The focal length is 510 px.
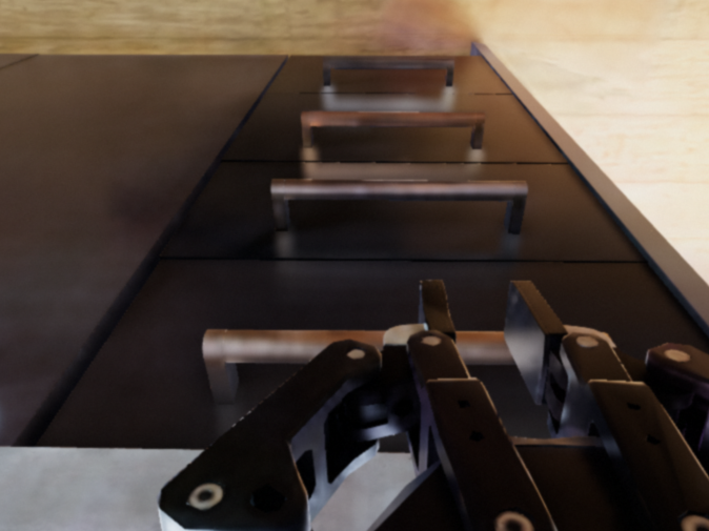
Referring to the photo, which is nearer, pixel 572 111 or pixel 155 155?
pixel 155 155

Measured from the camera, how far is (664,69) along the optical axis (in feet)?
3.04

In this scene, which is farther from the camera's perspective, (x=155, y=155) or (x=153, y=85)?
(x=153, y=85)

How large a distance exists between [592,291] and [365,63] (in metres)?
0.47

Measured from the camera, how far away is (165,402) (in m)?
0.23

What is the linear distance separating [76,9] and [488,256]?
3.072 ft

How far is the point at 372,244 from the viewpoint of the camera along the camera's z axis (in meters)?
0.34

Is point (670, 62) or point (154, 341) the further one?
point (670, 62)

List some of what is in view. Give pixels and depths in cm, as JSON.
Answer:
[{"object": "drawer", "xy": [379, 138], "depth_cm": 50.9}]

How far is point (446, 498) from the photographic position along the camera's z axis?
0.277 ft

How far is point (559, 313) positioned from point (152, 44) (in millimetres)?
925

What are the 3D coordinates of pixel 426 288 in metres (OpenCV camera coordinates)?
(0.023, 0.007, 0.159)

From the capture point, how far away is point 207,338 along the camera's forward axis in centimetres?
21.5

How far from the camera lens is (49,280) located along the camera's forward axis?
305mm

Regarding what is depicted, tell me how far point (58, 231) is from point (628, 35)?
3.156 ft

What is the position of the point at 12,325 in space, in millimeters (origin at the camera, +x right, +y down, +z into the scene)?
(-179, 31, 271)

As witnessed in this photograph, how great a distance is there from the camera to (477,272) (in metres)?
0.31

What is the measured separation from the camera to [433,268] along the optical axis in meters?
0.32
